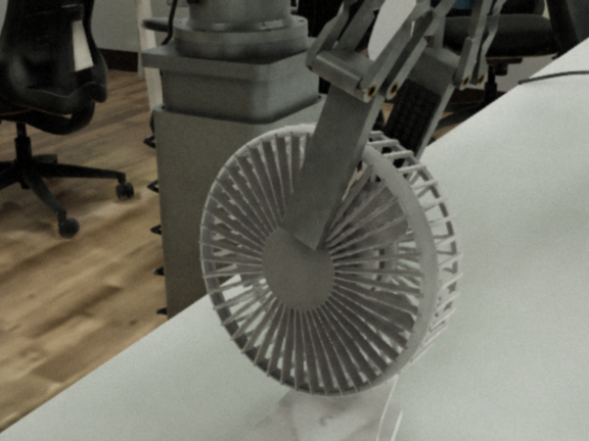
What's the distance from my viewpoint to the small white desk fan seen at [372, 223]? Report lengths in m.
0.414
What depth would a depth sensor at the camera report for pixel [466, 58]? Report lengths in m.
0.405
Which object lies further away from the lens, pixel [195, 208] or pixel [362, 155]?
pixel [195, 208]
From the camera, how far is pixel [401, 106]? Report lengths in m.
0.430
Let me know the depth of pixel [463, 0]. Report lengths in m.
0.379
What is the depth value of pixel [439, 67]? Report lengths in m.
0.418
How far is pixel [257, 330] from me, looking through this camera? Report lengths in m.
0.439
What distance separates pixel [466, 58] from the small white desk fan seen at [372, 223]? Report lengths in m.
0.087
